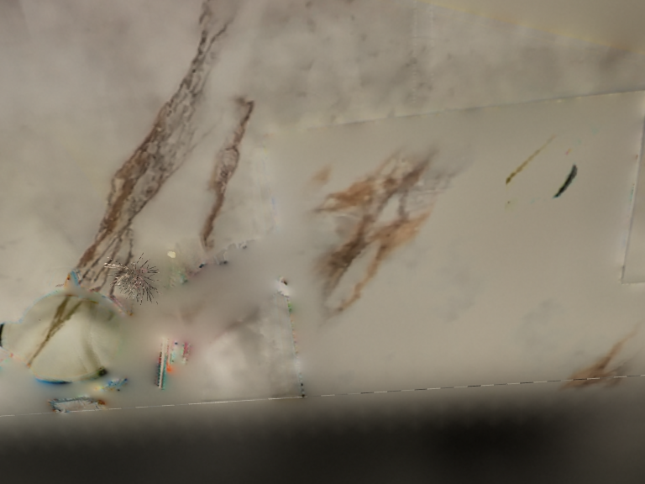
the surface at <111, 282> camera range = 481 mm.
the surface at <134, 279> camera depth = 484 mm.
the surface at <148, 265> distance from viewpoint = 488 mm.
